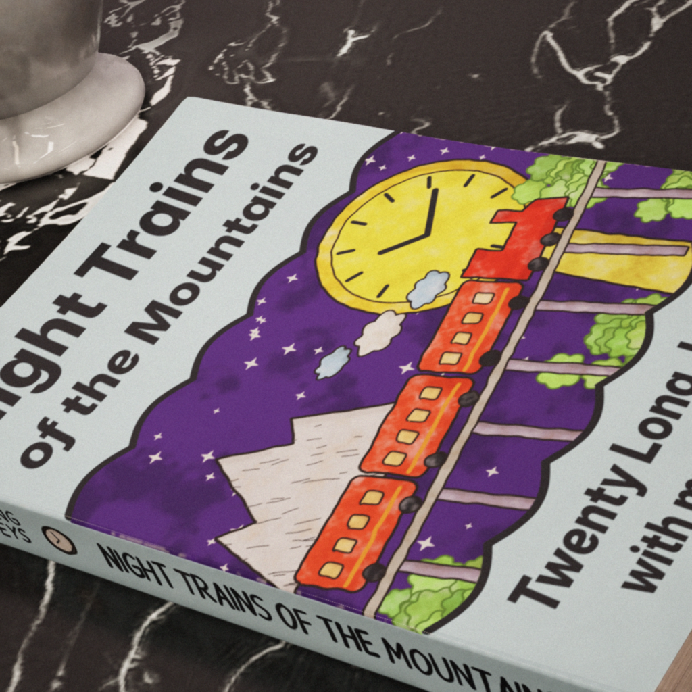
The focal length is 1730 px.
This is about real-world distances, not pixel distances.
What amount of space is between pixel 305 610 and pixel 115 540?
0.155 ft

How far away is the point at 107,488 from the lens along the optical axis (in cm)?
35.0

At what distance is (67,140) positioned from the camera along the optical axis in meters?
0.504

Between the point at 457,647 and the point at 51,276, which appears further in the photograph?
the point at 51,276

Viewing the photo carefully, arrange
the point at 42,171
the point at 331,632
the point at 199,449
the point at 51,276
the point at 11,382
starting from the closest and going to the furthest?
the point at 331,632 < the point at 199,449 < the point at 11,382 < the point at 51,276 < the point at 42,171

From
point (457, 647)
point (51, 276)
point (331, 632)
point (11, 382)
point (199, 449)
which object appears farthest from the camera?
point (51, 276)

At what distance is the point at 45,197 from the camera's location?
49.6cm

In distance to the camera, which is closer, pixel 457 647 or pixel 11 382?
pixel 457 647

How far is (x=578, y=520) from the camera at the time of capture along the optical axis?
0.304 meters

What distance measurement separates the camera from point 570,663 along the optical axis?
28.0 cm

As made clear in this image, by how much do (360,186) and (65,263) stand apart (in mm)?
74

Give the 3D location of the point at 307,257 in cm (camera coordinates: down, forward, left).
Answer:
(-2.0, 39.1, 0.9)

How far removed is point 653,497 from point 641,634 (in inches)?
1.22

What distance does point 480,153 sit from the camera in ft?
1.310

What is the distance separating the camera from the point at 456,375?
0.345 meters

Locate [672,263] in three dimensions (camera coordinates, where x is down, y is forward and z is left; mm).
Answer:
(-17, 351, -66)

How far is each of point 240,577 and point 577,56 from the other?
0.703ft

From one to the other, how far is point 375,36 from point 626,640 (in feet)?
0.914

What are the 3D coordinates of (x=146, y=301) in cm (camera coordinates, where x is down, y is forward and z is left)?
(-1.0, 39.7, 4.6)

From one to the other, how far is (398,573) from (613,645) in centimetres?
4.4

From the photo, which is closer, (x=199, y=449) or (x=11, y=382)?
(x=199, y=449)

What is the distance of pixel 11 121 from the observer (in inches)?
19.88

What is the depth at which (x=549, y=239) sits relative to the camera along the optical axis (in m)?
0.369
